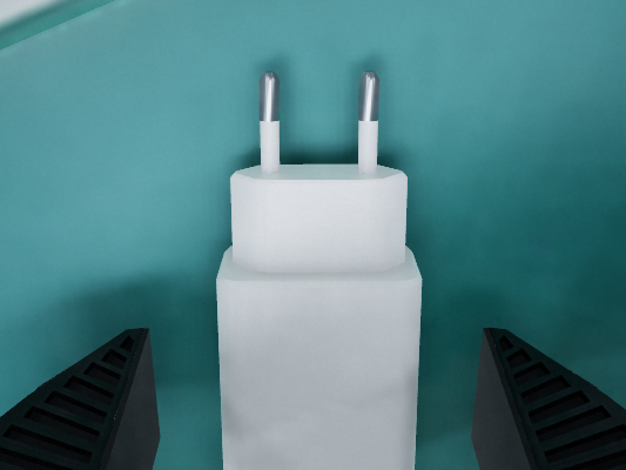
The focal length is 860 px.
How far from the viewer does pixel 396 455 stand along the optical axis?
0.169m

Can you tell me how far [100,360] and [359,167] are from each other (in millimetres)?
60

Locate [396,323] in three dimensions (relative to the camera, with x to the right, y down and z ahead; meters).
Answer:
(0.016, 0.017, 0.161)

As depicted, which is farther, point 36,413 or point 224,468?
point 224,468

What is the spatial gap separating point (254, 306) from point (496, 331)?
46 mm

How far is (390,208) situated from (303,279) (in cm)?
2.1

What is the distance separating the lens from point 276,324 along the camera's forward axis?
0.528 feet

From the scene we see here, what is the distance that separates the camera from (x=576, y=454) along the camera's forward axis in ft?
0.447

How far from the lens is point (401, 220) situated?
0.166 meters

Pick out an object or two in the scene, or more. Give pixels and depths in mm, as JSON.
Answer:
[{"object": "white charger", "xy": [315, 335], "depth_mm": 162}]

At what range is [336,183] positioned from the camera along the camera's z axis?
0.159 metres

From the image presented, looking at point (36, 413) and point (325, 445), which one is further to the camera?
point (325, 445)

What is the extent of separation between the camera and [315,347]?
16.2 cm

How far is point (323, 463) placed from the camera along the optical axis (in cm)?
17.0

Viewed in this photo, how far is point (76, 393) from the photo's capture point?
0.147 meters

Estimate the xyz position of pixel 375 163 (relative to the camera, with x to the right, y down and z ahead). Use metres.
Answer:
(0.012, -0.013, 0.163)
